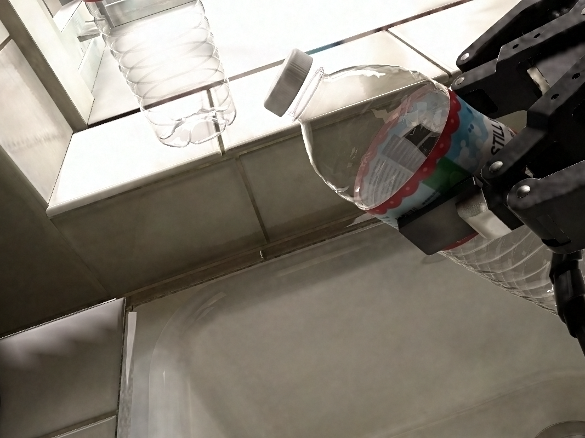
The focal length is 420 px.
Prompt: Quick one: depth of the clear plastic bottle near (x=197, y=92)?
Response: 10.0 inches

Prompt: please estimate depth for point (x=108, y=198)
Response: 10.6 inches

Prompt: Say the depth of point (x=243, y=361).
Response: 13.0 inches

